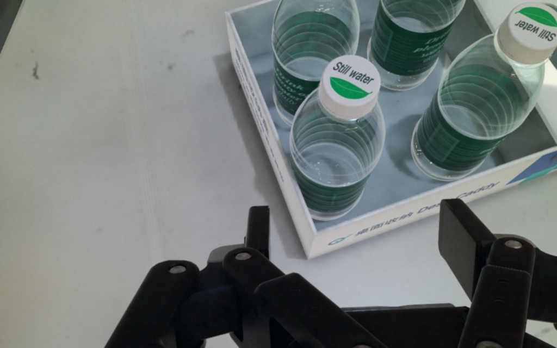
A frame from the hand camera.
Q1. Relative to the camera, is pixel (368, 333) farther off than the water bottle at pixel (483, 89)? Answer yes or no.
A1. no

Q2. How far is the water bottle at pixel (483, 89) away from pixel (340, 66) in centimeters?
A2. I get 10.3 centimetres.

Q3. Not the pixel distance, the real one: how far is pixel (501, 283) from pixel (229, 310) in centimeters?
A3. Around 7.3 centimetres, point to point.

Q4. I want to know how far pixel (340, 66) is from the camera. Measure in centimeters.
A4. It's 29.9 centimetres away.

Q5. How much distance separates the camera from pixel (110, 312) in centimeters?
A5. Looks like 44.2 centimetres.

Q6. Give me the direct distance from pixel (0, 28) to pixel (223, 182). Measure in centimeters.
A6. Straight line: 58.5 centimetres.

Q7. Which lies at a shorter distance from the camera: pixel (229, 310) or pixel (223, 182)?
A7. That would be pixel (229, 310).

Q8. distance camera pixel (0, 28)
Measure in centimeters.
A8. Estimated at 85.6 centimetres.

